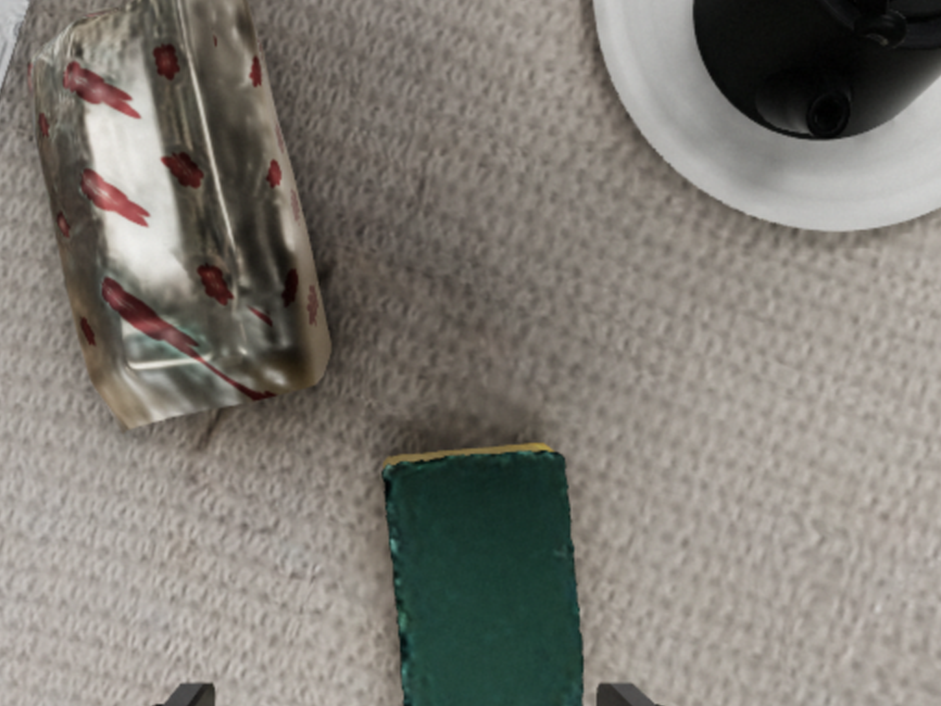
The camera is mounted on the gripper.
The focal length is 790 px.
Physically, the shiny wrapped package is about 5.3 in in length.
The breadth of the shiny wrapped package is about 3.3 in.
From where the picture was taken, the shiny wrapped package is about 10.2 in away.
